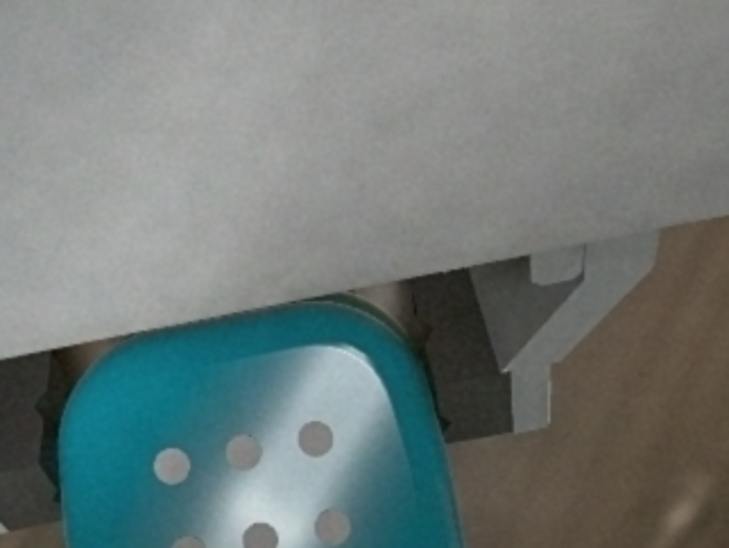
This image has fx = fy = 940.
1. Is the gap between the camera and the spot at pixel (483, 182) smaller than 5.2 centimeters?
No.
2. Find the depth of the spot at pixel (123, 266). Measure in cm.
8.0 centimeters.
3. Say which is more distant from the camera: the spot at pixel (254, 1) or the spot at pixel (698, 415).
The spot at pixel (698, 415).
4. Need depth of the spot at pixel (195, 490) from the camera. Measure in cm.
11.8 centimeters.
